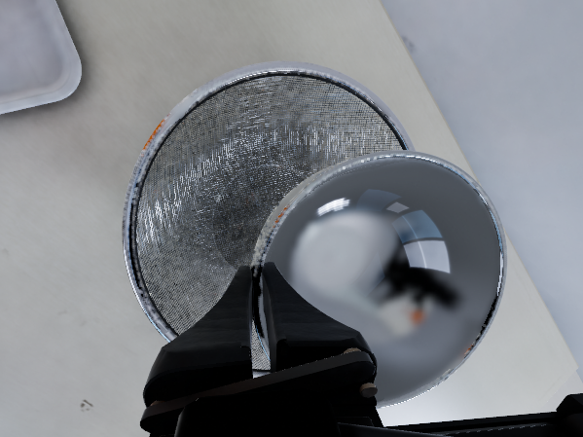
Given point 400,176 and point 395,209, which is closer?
point 400,176

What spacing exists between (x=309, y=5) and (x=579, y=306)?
1.612 ft

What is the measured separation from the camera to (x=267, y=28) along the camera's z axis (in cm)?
21.8

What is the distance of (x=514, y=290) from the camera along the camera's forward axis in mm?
377

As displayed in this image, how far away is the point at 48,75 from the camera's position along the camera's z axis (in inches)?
6.19

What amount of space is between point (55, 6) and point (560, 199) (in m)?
0.466

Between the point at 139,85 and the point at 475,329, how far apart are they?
0.287m

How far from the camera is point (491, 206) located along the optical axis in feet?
0.428

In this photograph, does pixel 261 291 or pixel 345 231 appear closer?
pixel 261 291

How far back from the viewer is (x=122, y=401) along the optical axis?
0.197 metres

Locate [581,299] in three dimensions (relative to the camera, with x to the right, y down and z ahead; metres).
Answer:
(0.357, 0.108, 0.354)

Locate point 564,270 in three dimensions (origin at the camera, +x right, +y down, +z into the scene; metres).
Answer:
(0.323, 0.068, 0.339)

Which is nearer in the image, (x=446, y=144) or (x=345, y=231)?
(x=345, y=231)

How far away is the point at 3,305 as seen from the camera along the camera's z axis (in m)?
0.157

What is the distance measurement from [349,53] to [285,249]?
0.694ft

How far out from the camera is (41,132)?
0.524 feet

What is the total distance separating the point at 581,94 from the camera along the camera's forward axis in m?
0.216
